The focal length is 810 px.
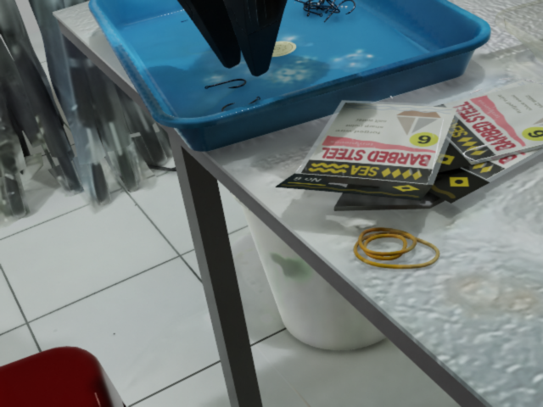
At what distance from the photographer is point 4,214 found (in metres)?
1.873

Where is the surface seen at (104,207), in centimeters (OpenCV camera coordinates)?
(-38.4, 0.9, 186.7)

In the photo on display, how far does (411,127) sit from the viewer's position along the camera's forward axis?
43.3 centimetres

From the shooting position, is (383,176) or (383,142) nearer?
(383,176)

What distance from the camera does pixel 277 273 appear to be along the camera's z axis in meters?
1.312

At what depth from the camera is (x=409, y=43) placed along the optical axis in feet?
1.820

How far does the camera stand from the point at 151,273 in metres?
1.636

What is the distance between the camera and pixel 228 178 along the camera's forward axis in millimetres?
461

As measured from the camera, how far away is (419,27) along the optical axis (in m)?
0.557

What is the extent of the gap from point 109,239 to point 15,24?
0.491 metres

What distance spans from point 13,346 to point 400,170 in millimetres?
1263

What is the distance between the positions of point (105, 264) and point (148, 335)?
0.261 metres

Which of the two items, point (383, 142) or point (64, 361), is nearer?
point (383, 142)

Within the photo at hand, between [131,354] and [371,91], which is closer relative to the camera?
[371,91]

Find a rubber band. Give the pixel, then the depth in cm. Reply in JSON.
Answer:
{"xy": [401, 233], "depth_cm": 37.2}

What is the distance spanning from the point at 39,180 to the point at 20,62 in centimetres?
38.3

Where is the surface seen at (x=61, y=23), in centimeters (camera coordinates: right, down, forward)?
(-18.6, -15.9, 71.7)

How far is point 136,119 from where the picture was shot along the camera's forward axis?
1904 millimetres
